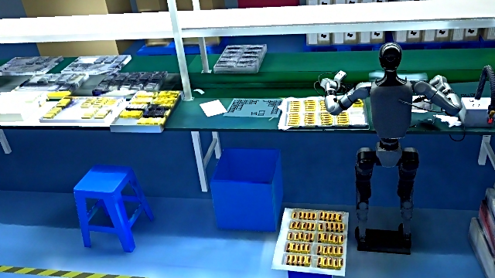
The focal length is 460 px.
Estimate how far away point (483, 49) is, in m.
3.367
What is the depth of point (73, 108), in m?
3.148
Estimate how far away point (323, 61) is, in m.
3.466
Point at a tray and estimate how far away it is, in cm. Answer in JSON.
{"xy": [83, 110], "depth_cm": 310.1}
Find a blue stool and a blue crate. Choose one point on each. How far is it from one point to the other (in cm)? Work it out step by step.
Blue stool: at (105, 190), depth ≈ 284.7 cm
Blue crate: at (258, 191), depth ≈ 289.3 cm
Difference in the image plane ≈ 94.5 cm
Depth difference = 289.3 - 284.7 = 4.6 cm
Distance = √(difference in the image plane² + depth difference²) = √(94.5² + 4.6²) = 94.6 cm
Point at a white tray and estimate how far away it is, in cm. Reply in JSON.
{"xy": [361, 123], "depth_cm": 262.6}
